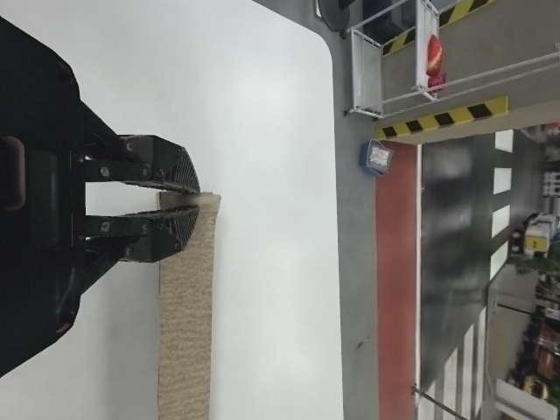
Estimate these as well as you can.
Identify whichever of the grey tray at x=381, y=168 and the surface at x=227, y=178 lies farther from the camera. The grey tray at x=381, y=168
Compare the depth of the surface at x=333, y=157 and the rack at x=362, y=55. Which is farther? The rack at x=362, y=55
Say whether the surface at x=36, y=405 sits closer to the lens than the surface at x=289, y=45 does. Yes
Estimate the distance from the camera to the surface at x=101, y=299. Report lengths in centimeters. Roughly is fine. Approx. 22 centimeters
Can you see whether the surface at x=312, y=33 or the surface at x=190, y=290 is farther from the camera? The surface at x=312, y=33
